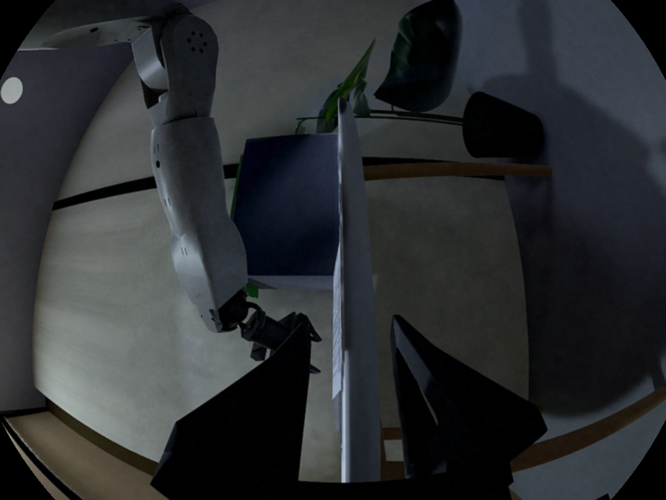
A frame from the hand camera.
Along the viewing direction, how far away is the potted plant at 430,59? Close to 48.4cm.
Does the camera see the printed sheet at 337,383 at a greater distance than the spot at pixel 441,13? No
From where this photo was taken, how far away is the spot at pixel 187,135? The camera is 26.5cm from the spot at pixel 187,135.
